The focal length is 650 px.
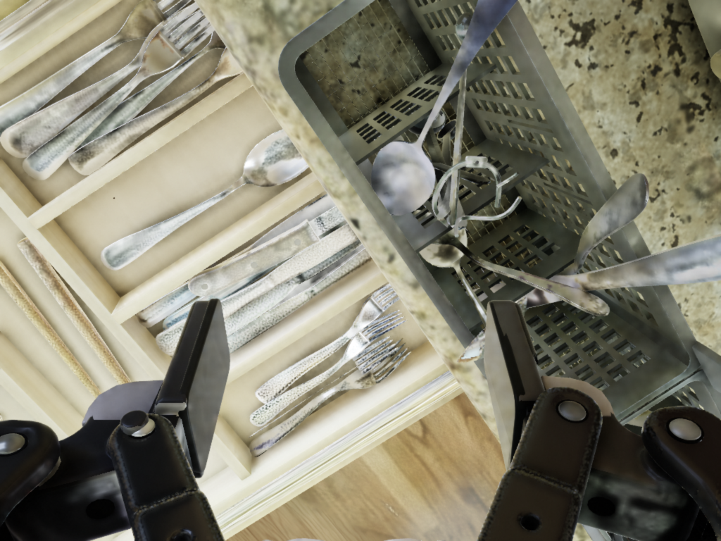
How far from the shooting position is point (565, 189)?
33.9 centimetres

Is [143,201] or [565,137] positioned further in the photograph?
[143,201]

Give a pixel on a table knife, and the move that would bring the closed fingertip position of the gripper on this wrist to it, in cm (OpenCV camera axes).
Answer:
(240, 338), offset (-10.3, 4.6, 39.2)

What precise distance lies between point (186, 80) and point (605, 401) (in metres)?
0.442

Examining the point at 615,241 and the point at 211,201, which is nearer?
the point at 615,241

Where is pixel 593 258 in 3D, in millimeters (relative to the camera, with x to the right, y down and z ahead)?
(134, -7, 372)

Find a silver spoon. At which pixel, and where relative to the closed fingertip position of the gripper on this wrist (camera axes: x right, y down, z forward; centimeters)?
[405,164], offset (2.7, -7.3, 20.1)

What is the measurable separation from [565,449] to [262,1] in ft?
1.116

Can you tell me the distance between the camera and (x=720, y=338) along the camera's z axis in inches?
19.60

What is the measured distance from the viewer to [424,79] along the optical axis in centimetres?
39.1

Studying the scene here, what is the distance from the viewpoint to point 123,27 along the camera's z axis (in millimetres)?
465

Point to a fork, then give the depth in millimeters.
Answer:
(69,139), 487 millimeters

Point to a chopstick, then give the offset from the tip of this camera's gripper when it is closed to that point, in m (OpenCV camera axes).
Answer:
(70, 303), offset (-0.235, 0.014, 0.357)

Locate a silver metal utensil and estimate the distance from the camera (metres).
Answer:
[456,216], 0.324 metres

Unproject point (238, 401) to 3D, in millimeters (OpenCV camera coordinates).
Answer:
(-111, 119, 590)

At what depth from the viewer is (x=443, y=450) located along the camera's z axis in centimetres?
159.2

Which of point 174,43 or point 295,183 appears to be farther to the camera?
point 295,183

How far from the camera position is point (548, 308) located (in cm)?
44.3

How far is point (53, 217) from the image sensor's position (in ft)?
1.569

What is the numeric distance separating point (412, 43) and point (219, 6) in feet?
0.382

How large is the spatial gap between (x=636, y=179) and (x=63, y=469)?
0.233 meters

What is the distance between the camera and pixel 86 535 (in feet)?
0.393
